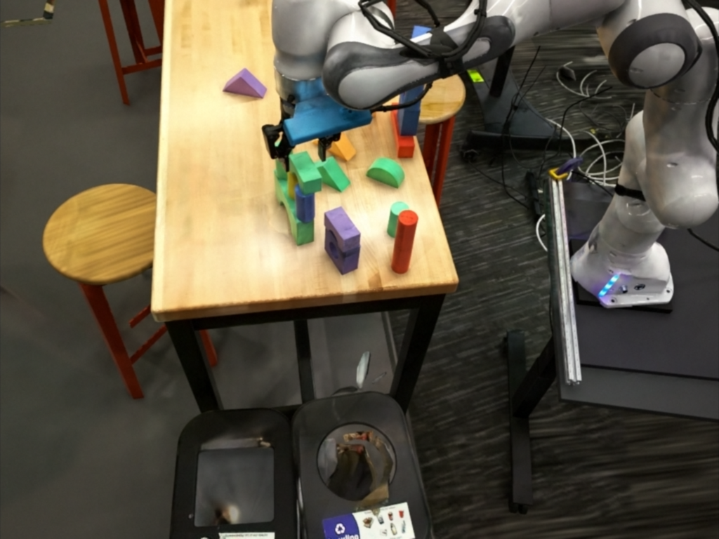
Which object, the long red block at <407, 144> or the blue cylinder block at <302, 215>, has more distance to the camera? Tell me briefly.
The long red block is more distant.
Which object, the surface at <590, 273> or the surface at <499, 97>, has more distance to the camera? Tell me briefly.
The surface at <499, 97> is more distant.
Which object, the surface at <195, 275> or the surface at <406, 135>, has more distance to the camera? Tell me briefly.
The surface at <406, 135> is more distant.
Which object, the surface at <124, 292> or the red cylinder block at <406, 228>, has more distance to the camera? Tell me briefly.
The surface at <124, 292> is more distant.
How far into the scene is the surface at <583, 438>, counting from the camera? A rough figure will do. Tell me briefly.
I'd say 7 ft.
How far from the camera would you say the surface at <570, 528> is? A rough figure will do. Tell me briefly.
Its depth is about 6 ft.
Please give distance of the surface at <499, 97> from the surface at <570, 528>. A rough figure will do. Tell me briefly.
It's about 6 ft.
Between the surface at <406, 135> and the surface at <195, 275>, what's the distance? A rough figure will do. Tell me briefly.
Looks like 2 ft.
